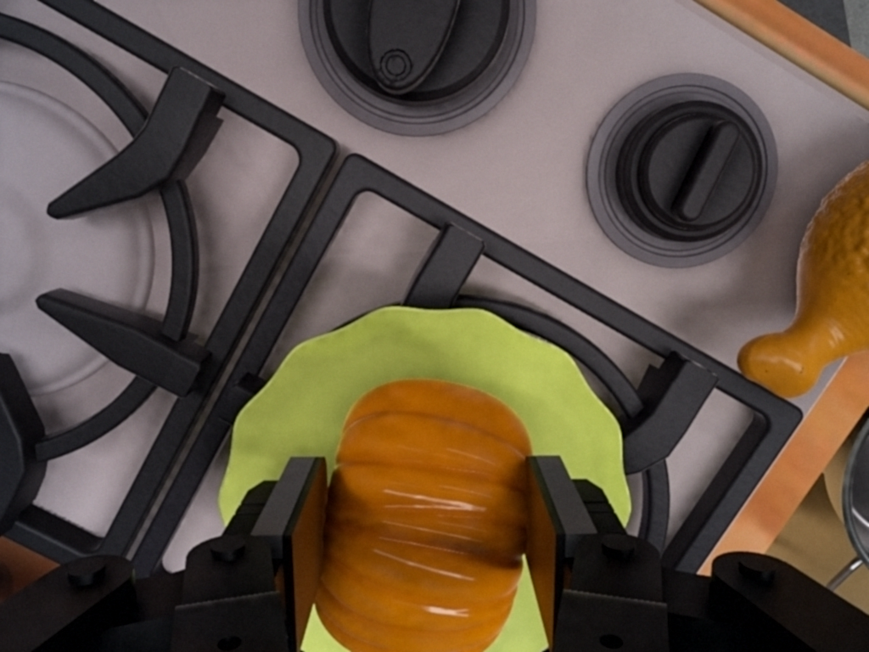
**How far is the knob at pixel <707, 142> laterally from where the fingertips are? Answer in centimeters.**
Close to 7.0 centimeters right.

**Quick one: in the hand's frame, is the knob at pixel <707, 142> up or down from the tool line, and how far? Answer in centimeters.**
7.4 centimeters up in the wrist view.

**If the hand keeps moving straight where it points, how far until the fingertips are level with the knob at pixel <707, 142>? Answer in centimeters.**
5.1 centimeters ahead.

